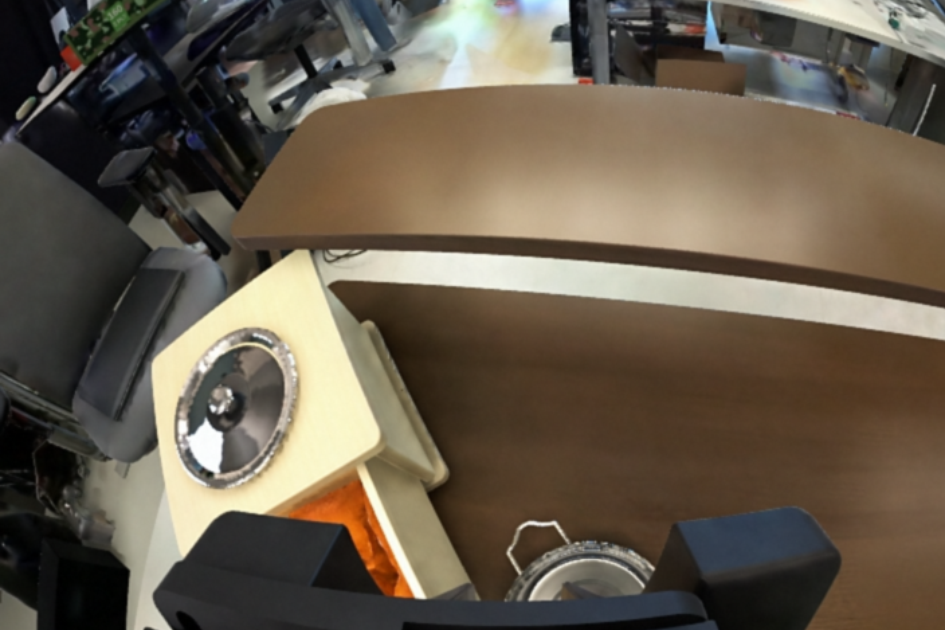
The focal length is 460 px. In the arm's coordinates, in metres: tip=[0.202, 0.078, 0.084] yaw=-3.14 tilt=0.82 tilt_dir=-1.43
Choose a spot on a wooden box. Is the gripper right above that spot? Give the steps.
Wooden box: at (371, 422)
Spot straight below the gripper: (551, 577)
Gap right in the image ≈ -0.074 m
Gap up in the image ≈ 0.074 m
Image right, in the arm's axes = (cos(yaw), sin(yaw)) = (cos(-3.14), sin(-3.14)) = (-1.000, -0.002)
Image up, in the arm's axes = (-sin(yaw), cos(yaw)) = (0.002, -1.000)
Move = gap right * image right + gap up * image up = -0.074 * (-1.000, -0.002) + 0.074 * (0.002, -1.000) = (0.074, -0.074) m
New position = tip + move = (0.202, 0.078) + (0.074, -0.074) = (0.276, 0.004) m
Length of the move = sqrt(0.074^2 + (-0.074)^2) = 0.105 m
Lined up (within 0.02 m)? 0.105 >= 0.02, so no
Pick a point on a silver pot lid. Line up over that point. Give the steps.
Silver pot lid: at (219, 394)
Spot straight below the gripper: (551, 577)
Gap right in the image ≈ -0.167 m
Gap up in the image ≈ 0.086 m
Image right, in the arm's axes = (cos(yaw), sin(yaw)) = (cos(-3.14), sin(-3.14)) = (-1.000, -0.002)
Image up, in the arm's axes = (-sin(yaw), cos(yaw)) = (0.002, -1.000)
Move = gap right * image right + gap up * image up = -0.167 * (-1.000, -0.002) + 0.086 * (0.002, -1.000) = (0.167, -0.086) m
New position = tip + move = (0.202, 0.078) + (0.167, -0.086) = (0.369, -0.008) m
Length of the move = sqrt(0.167^2 + (-0.086)^2) = 0.188 m
Already lined up (within 0.02 m)? 0.188 >= 0.02, so no
